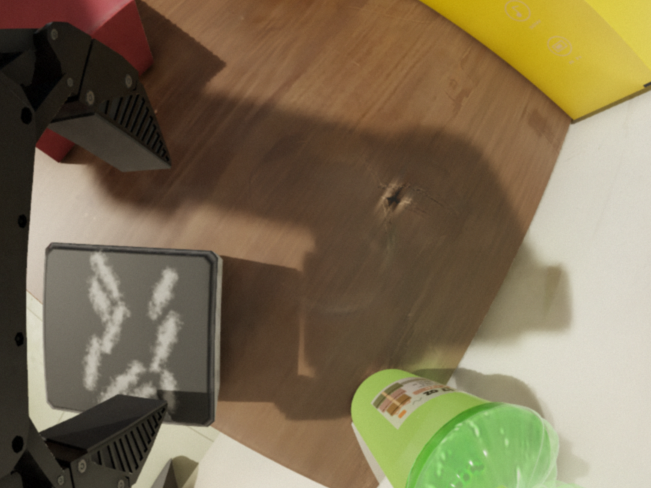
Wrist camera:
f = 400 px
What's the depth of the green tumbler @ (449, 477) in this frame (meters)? Depth: 0.141 meters.
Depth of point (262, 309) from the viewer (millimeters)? Somewhere near 284 millimeters.
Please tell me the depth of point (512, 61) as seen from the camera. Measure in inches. 13.7 inches or so.
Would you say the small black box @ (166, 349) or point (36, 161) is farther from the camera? Point (36, 161) is the more distant one.
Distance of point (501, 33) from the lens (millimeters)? Close to 322 millimeters.
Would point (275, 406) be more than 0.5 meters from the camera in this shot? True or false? false
